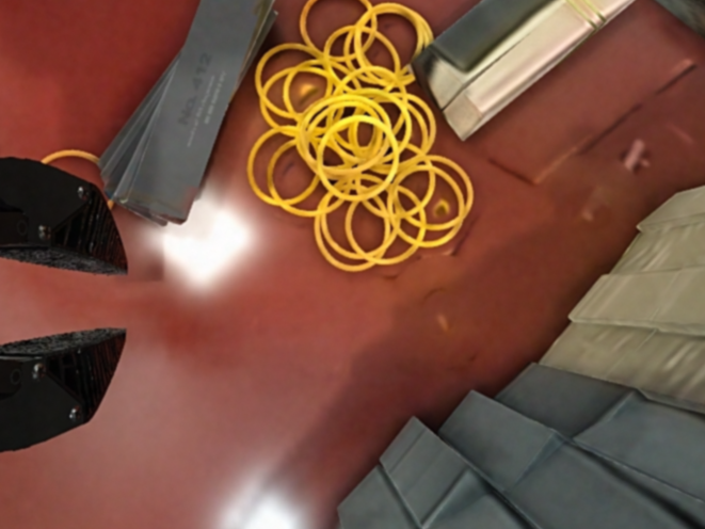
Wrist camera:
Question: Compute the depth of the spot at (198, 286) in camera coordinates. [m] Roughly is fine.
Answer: 0.23

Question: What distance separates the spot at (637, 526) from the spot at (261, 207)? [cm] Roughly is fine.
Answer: 20

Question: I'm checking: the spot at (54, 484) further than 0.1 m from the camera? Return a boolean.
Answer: true

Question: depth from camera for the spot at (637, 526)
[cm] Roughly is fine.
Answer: 13

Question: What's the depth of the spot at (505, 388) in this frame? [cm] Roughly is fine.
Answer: 26

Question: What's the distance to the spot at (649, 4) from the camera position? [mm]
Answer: 294

